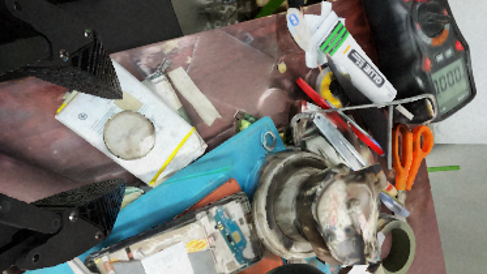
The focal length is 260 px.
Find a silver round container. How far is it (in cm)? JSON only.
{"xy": [128, 129], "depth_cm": 20.4}
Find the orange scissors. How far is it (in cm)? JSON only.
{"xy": [405, 167], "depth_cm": 35.1}
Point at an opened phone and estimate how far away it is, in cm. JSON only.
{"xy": [169, 268], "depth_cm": 21.7}
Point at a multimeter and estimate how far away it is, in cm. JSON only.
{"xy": [400, 35], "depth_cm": 29.2}
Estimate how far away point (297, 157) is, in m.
0.251
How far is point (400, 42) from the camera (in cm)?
29.5
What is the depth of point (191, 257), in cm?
22.4
